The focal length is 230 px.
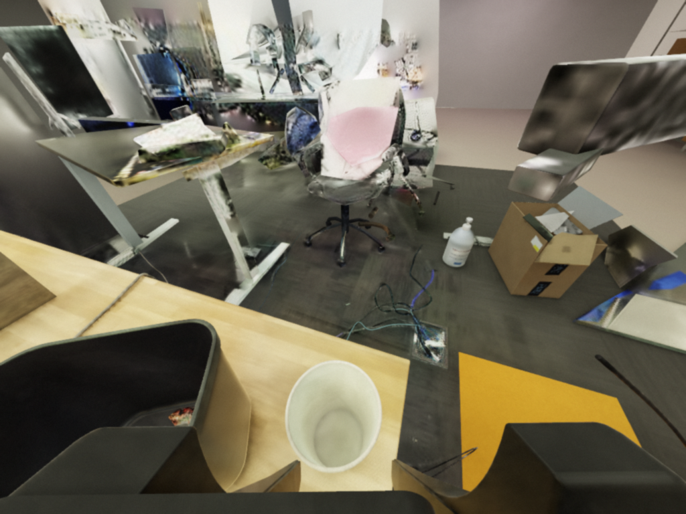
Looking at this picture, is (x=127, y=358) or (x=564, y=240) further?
(x=564, y=240)

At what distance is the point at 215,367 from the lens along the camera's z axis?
0.20 metres

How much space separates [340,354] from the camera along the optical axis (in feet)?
1.21

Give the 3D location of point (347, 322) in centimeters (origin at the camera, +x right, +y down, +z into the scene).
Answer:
(2.4, 36.0, 124.8)

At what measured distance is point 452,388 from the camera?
984 millimetres

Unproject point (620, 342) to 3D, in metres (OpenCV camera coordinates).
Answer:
(1.360, 0.419, 1.123)

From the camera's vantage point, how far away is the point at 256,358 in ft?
1.21

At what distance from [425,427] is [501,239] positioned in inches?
49.00

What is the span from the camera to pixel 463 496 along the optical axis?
5.6cm

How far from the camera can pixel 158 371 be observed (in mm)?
266

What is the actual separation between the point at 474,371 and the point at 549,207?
1150 mm

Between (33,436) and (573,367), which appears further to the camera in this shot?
(573,367)

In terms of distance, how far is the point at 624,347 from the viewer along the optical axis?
43.37 inches

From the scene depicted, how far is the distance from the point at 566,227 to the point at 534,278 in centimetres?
32.6

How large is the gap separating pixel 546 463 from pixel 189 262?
78.97 inches

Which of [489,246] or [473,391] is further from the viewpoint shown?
[489,246]

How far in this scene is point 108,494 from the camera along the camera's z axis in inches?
1.23
